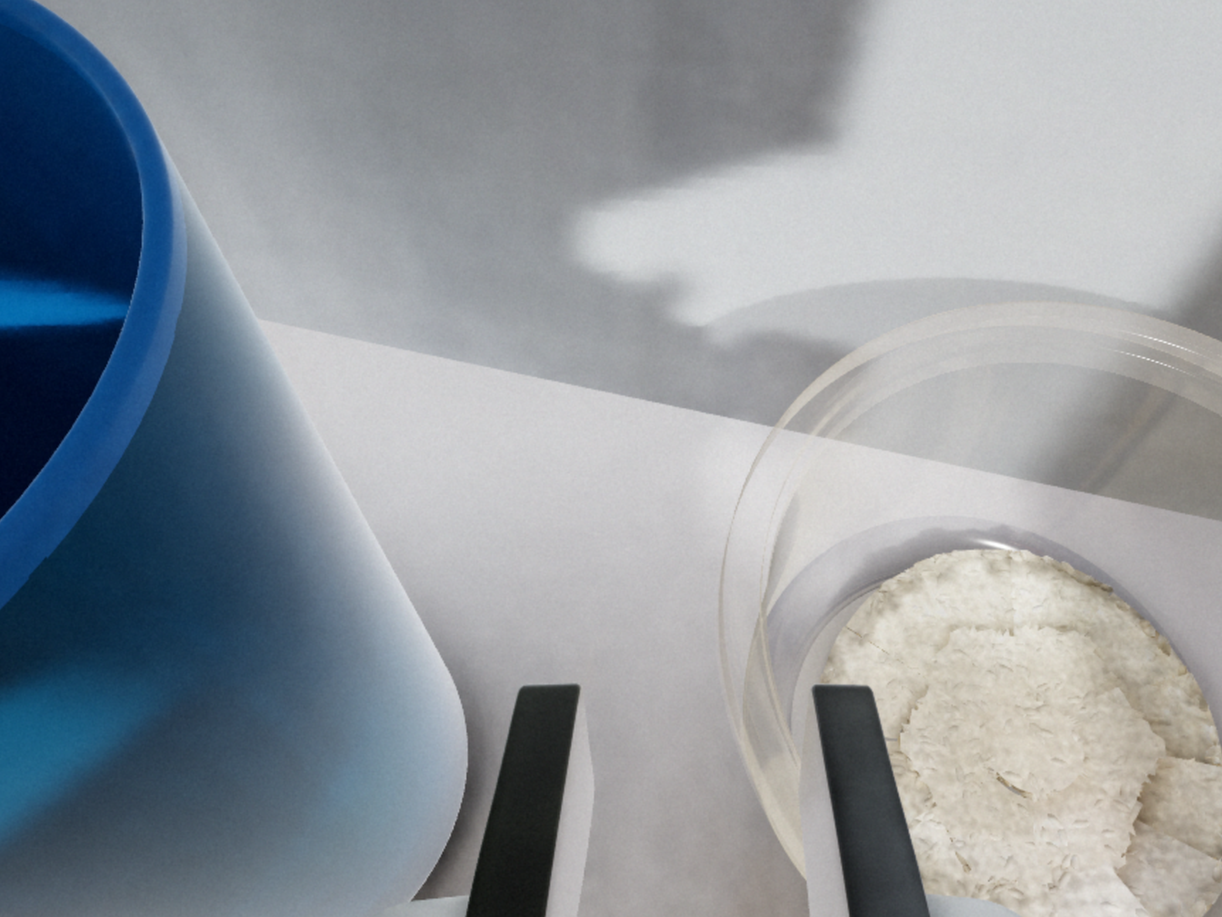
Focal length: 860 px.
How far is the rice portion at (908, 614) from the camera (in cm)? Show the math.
Physical size ≈ 2.2 cm
Opposite edges: (873, 592), (949, 640)
Apparent size = √((949 - 873)² + (640 - 592)²) = 90 px
Depth = focal length · physical size / apparent size = 860 · 2.2 / 90 = 21.0 cm
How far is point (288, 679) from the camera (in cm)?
9.5
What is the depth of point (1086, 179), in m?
0.162
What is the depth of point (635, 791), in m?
0.199
